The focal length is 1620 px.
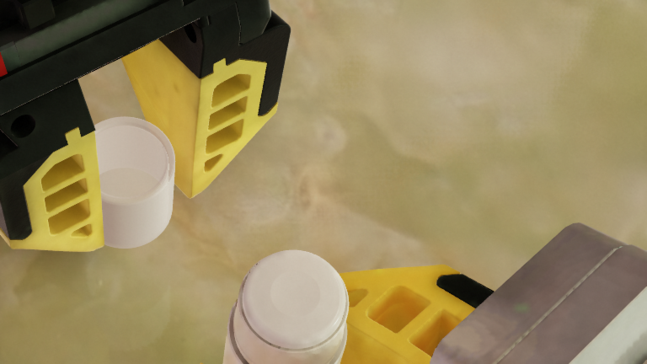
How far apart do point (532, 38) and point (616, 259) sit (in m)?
0.241

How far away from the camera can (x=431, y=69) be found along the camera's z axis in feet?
1.611

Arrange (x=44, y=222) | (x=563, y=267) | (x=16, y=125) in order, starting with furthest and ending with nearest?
1. (x=44, y=222)
2. (x=16, y=125)
3. (x=563, y=267)

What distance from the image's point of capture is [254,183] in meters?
0.467

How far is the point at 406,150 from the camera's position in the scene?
47.7cm

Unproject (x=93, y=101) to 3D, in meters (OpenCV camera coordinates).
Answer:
(-0.068, -0.024, 0.474)

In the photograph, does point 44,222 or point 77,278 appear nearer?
point 44,222

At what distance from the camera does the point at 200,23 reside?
0.358 m

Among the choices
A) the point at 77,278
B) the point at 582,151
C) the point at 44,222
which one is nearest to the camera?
the point at 44,222

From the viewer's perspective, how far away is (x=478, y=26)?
0.500 meters

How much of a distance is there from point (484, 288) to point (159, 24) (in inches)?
3.56

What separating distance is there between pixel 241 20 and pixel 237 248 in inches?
4.23

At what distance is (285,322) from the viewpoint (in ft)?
1.050

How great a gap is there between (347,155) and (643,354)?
216 millimetres

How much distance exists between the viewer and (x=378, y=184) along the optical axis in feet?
1.544

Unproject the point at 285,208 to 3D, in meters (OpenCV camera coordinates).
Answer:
(-0.011, 0.008, 0.464)

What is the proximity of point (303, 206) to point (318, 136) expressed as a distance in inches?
0.94

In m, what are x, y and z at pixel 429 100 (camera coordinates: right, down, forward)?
(0.032, -0.024, 0.486)

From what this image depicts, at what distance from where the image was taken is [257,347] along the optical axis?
32.5 cm

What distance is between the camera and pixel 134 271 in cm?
45.0

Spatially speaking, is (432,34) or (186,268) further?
(432,34)
